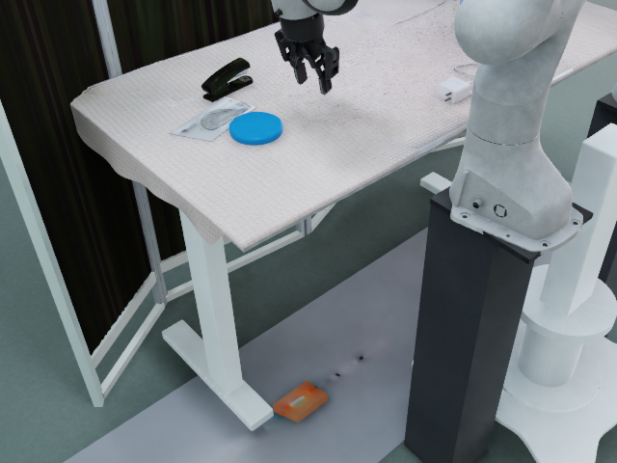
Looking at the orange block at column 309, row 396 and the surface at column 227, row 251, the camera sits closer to the orange block at column 309, row 396.
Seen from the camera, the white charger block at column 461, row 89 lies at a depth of 140 centimeters.
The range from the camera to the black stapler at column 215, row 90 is 142 centimeters.
